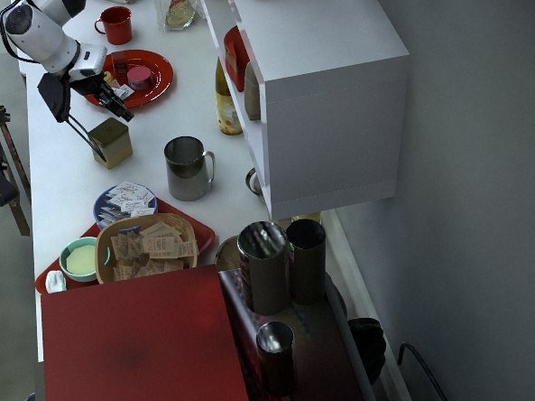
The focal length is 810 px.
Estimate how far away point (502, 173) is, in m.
0.872
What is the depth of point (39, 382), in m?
1.027
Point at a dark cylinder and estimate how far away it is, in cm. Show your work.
Position in the image: (310, 258)
Edges: (288, 263), (325, 260)
Span in pixels = √((325 − 288)² + (263 − 260)²) = 37 px
True span ≈ 4.9 cm
Depth = focal length × true span / span in pixels = 810 × 4.9 / 37 = 107.3 cm
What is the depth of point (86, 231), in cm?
184.9
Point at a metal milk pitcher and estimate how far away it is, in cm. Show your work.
Position in the image: (183, 177)
Edges: (189, 136), (189, 201)
Span in pixels = 201 − 136 = 65 px
True span ≈ 15.3 cm
Depth = focal length × true span / span in pixels = 810 × 15.3 / 65 = 190.7 cm
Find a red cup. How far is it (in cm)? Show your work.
Position in the image: (123, 33)
Edges: (112, 7), (115, 45)
Span in pixels = √((115 − 112)² + (45 − 7)²) = 38 px
True span ≈ 11.3 cm
Depth = focal length × true span / span in pixels = 810 × 11.3 / 38 = 240.9 cm
